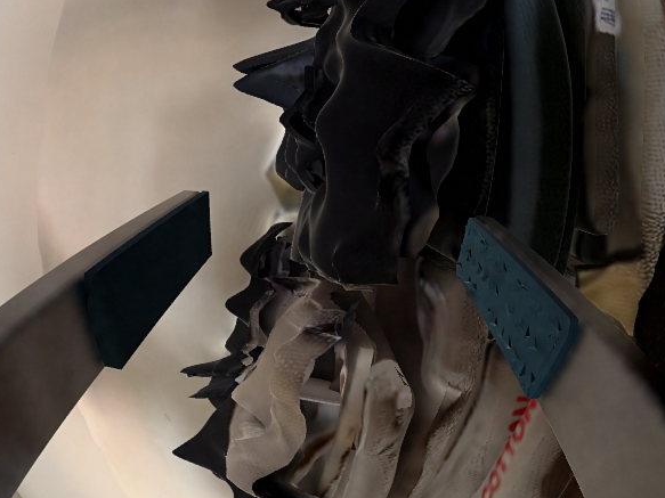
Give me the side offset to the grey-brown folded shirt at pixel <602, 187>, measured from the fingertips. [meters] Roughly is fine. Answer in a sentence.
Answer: The lateral move that lines the hand up with the grey-brown folded shirt at pixel <602, 187> is 0.14 meters right.
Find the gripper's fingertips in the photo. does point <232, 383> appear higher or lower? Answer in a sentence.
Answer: In the photo, point <232, 383> appears lower than the gripper's fingertips.
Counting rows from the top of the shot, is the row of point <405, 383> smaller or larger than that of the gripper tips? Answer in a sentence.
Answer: The row number is larger for point <405, 383>.
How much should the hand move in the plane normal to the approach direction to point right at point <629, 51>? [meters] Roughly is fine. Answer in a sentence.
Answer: The alignment correction needed for point <629, 51> in the end effector's frame is 0.16 meters right and 0.09 meters up.
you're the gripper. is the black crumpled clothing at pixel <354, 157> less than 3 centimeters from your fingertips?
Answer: No
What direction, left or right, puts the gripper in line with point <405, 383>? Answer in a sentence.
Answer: Horizontally, point <405, 383> is offset from the gripper to the right.
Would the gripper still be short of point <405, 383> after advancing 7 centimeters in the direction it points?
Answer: No
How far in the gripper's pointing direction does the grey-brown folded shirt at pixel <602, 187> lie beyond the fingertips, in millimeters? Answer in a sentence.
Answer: The approach-axis offset between the TCP and the grey-brown folded shirt at pixel <602, 187> is 47 millimeters.
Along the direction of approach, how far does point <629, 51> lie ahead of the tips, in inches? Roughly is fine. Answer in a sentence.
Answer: Counting only the direction the gripper points, point <629, 51> is ahead of the jaw tips by 2 inches.
